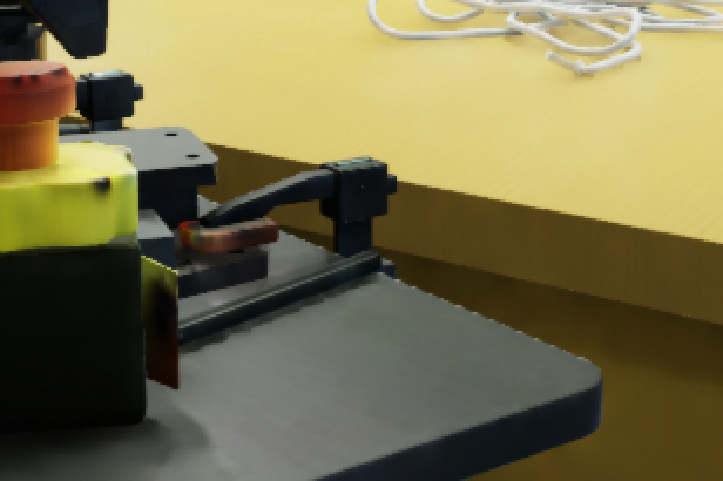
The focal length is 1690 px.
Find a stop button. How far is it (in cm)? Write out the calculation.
Pixel: (104, 306)
Edges: (47, 61), (70, 428)
Apparent span = sqrt((70 - 47)^2 + (428 - 61)^2) = 368 px
Physical span ≈ 12.6 cm
Depth = focal length * physical span / apparent span = 1690 * 12.6 / 368 = 57.9 cm
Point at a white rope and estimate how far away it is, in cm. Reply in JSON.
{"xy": [707, 26], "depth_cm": 123.3}
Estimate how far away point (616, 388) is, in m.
0.900
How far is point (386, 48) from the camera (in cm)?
121.4
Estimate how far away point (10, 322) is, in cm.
56.2
